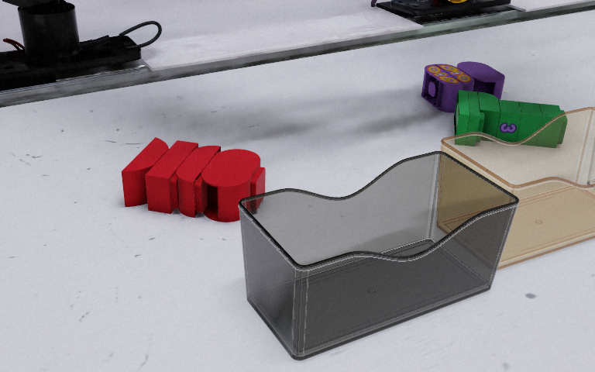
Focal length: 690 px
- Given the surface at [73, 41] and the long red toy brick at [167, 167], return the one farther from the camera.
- the surface at [73, 41]
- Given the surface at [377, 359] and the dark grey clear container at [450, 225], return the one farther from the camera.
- the dark grey clear container at [450, 225]
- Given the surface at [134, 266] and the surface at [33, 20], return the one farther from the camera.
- the surface at [33, 20]
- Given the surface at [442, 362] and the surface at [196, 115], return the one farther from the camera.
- the surface at [196, 115]
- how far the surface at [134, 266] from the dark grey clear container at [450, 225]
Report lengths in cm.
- around 22.3 centimeters
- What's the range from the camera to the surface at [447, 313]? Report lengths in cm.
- around 44.1 centimeters
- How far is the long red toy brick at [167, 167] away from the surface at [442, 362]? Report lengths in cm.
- around 25.5 centimeters
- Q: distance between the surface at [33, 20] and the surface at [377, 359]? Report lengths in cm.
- around 55.1 centimeters
